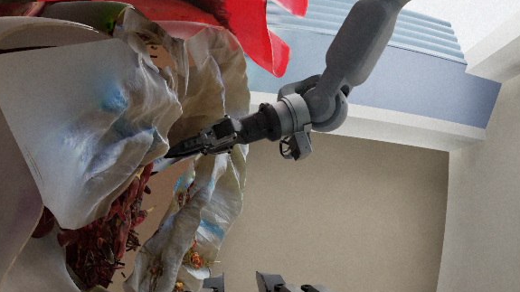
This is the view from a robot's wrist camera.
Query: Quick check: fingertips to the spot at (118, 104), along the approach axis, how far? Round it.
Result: 2 cm.
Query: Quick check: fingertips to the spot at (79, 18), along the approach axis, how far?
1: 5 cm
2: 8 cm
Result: 2
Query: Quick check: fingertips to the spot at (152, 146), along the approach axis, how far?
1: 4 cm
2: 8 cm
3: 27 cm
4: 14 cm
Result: 4
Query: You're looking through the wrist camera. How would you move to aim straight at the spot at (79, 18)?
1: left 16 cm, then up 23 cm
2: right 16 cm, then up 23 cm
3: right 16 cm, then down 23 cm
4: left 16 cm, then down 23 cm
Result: 1
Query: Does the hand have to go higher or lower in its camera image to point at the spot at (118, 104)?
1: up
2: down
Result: 1
